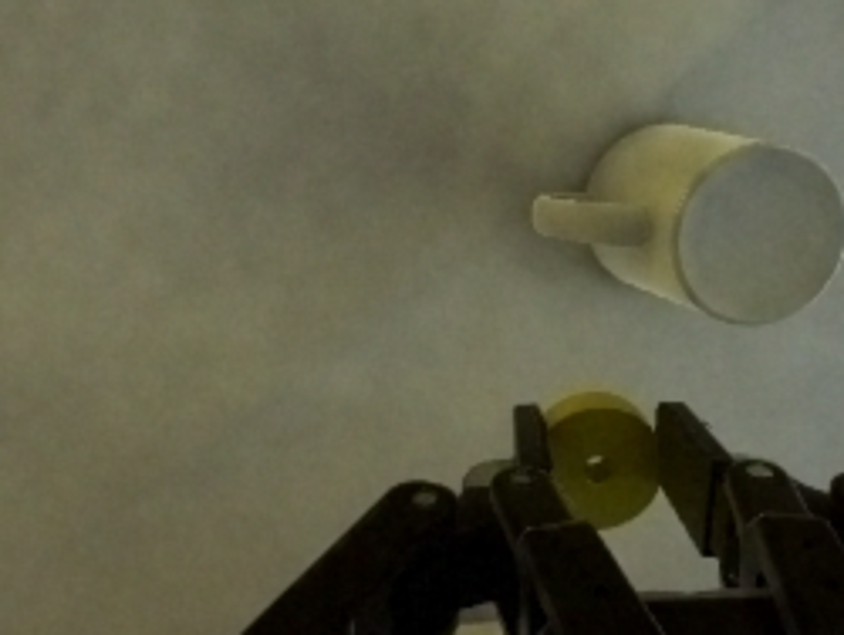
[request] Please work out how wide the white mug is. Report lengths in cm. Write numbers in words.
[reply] Six centimetres
